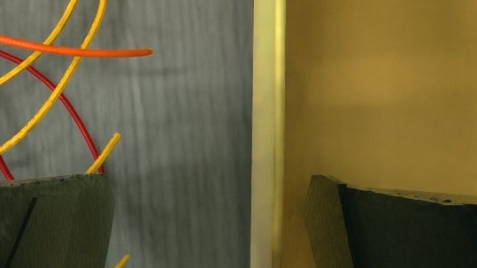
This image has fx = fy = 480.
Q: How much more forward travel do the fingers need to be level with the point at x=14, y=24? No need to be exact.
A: 2 in.
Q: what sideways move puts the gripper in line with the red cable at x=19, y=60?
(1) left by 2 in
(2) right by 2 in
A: 1
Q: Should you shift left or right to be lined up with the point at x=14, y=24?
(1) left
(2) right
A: 1
